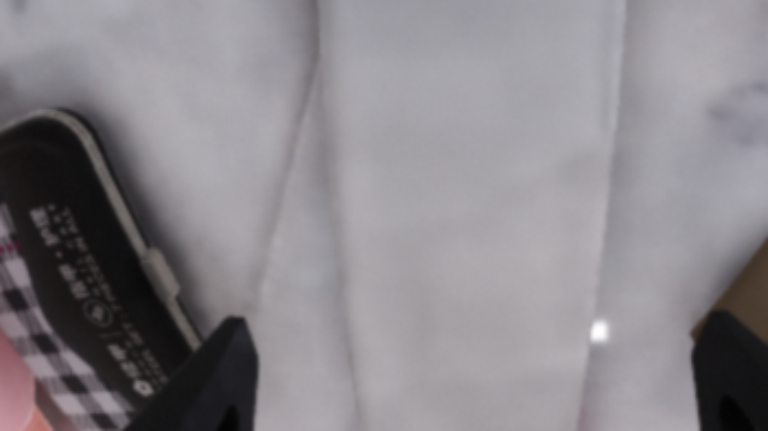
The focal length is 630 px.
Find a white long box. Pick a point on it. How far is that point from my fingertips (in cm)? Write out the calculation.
Where the fingertips would meet: at (481, 342), depth ~ 10.6 cm
White long box: at (456, 219), depth ~ 12.3 cm
Forward = object depth - fingertip depth = 12.3 - 10.6 = 1.7 cm
Right of the fingertips ~ -0.4 cm
Down from the fingertips ~ -1.9 cm
Total distance = sqrt(forward**2 + right**2 + down**2) = sqrt(1.7**2 + (-0.4)**2 + (-1.9)**2) = 2.6 cm
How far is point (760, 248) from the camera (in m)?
0.155
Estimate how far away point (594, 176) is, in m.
0.120
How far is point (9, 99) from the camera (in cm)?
14.2
